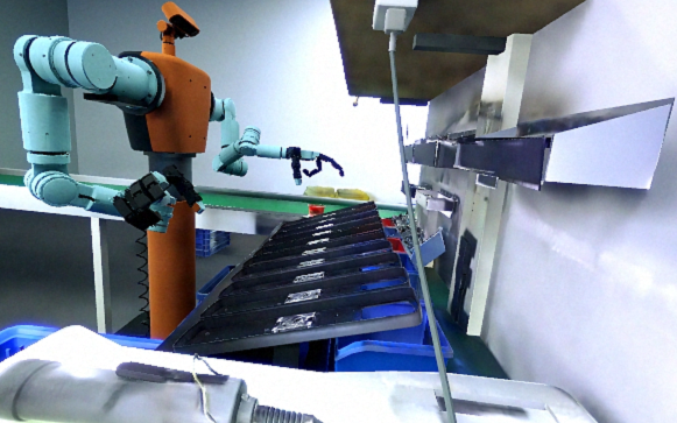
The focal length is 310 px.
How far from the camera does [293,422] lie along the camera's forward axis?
0.783 ft

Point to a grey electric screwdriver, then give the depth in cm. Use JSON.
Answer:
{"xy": [25, 386], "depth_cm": 23.3}

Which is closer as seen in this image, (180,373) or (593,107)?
(180,373)

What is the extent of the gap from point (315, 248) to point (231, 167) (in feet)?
2.484

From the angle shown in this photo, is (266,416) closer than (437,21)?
Yes

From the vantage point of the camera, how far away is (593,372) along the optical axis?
12.67 inches

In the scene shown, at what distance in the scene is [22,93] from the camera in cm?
63.9

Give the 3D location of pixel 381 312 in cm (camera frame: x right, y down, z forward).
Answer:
(6.7, 15.9, 49.2)

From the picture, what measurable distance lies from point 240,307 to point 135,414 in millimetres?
320

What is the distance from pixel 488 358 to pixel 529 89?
1.421 feet

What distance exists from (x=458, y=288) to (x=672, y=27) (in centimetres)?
45.7

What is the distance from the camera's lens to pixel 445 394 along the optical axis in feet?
0.813

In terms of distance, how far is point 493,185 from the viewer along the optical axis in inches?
14.71

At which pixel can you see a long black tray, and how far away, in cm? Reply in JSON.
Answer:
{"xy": [397, 273], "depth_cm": 51.8}

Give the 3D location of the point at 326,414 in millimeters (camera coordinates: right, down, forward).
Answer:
(-10, 176, 274)

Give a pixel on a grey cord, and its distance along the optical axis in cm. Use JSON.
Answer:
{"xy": [418, 259], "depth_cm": 31.5}

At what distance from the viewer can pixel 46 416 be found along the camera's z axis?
0.754 feet

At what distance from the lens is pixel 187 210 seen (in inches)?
42.82

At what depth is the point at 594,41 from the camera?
0.355m

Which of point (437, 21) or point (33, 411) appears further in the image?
point (437, 21)
